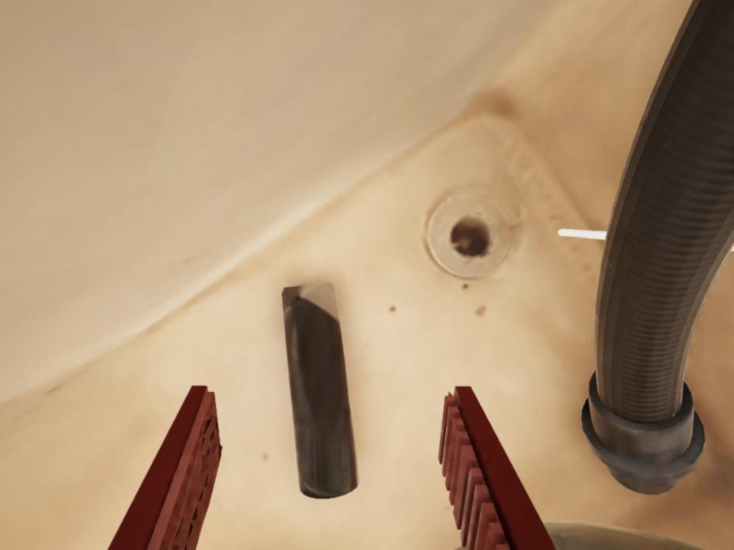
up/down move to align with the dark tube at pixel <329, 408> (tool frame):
89 millimetres down.
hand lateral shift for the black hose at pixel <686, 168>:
94 millimetres to the right.
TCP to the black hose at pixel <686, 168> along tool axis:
28 millimetres.
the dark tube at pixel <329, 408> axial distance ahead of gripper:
109 millimetres.
